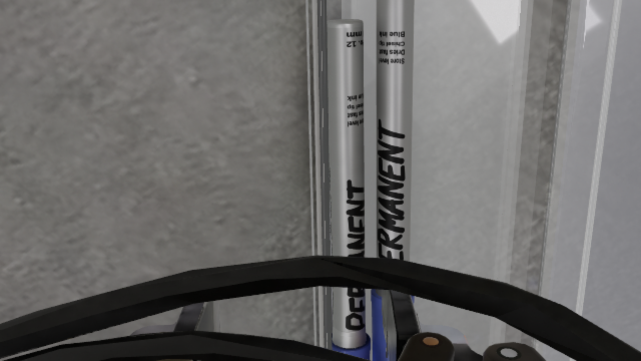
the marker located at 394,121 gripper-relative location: Right 0.032 m, then up 0.053 m, then forward 0.031 m.
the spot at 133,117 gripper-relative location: Left 0.064 m, then up 0.051 m, then forward 0.047 m.
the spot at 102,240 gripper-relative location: Left 0.081 m, then up 0.001 m, then forward 0.047 m.
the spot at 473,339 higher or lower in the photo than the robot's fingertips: Lower.
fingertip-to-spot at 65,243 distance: 0.107 m.
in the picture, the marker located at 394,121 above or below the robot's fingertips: Above.
